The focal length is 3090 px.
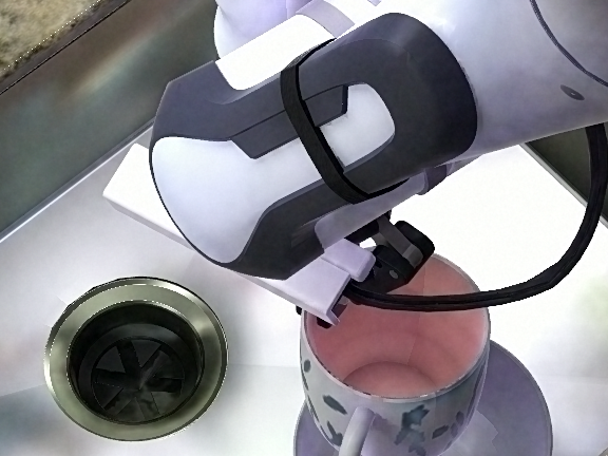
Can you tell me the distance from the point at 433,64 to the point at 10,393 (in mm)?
675

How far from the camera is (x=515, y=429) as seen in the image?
1.736 meters

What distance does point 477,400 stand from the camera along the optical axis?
5.380 feet

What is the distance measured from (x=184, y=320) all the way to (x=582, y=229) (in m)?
0.443

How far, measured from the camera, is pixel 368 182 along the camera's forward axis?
1228 millimetres

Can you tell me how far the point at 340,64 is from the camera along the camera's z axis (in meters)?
1.202

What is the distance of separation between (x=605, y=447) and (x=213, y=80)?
1.691 feet

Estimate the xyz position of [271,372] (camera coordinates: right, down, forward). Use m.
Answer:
(-0.019, 0.083, 1.788)

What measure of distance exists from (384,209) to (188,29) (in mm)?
482

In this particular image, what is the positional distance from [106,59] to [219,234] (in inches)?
18.09

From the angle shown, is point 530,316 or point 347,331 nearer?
point 347,331

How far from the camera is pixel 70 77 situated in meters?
1.759

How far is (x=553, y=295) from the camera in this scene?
1.806m

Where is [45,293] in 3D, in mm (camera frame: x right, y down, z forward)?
(-151, 39, 1814)

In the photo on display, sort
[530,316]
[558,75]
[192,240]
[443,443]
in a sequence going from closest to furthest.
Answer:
[558,75] → [192,240] → [443,443] → [530,316]

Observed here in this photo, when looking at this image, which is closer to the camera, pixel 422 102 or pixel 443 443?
pixel 422 102

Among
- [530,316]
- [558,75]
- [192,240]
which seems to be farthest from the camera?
[530,316]

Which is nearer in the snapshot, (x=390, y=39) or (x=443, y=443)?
(x=390, y=39)

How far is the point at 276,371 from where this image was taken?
1.788 m

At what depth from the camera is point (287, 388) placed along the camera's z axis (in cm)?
178.2

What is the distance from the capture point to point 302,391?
178.1 centimetres

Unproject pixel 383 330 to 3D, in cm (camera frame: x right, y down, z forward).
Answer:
(4.4, 5.6, 169.5)
